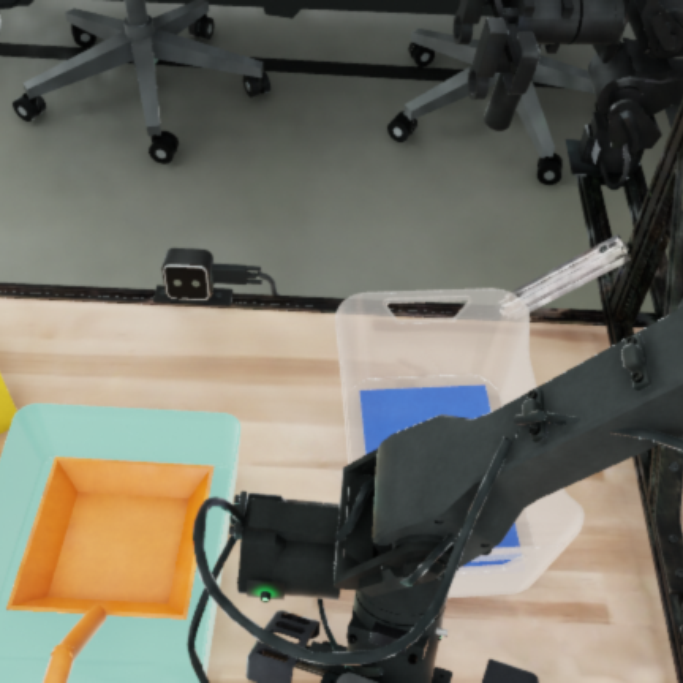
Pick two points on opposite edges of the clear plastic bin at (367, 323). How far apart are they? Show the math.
Real span ≈ 17.3 cm
Edge pixels: (341, 379), (531, 362)
Span in pixels = sqrt((531 - 341)^2 + (379 - 362)^2) = 191 px
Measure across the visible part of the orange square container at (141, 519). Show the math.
Real span ≈ 13.4 cm
Edge pixels: (24, 555), (192, 585)
Span in pixels = sqrt((192 - 24)^2 + (585 - 555)^2) = 171 px
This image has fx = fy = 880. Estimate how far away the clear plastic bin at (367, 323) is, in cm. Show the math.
Depth = focal length * real span / span in pixels = 880 * 17.3 / 191 = 79.7 cm
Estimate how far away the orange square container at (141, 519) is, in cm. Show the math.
Depth = focal length * real span / span in pixels = 880 * 13.4 / 171 = 69.0 cm
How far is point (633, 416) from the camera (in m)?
0.38
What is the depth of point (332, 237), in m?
2.17
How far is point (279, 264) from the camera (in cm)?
210.5
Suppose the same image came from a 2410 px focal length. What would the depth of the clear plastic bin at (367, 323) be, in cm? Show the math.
Depth = focal length * real span / span in pixels = 2410 * 17.3 / 191 = 218.3 cm
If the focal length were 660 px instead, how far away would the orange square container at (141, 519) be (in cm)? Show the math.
Depth = focal length * real span / span in pixels = 660 * 13.4 / 171 = 51.7 cm
